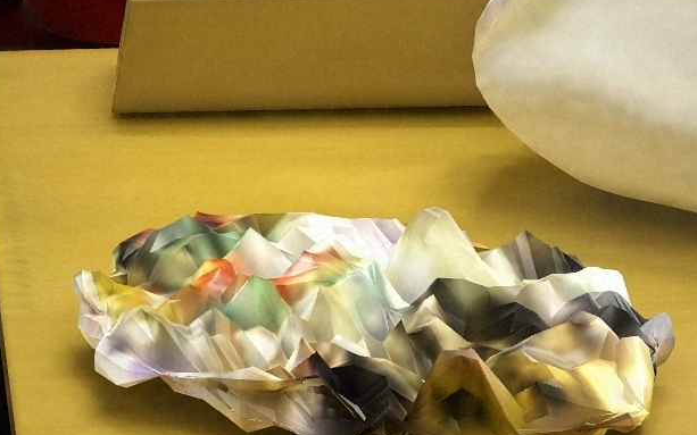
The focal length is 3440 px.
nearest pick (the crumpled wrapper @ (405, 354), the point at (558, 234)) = The crumpled wrapper @ (405, 354)
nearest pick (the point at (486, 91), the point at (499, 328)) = The point at (499, 328)
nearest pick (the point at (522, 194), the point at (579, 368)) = The point at (579, 368)
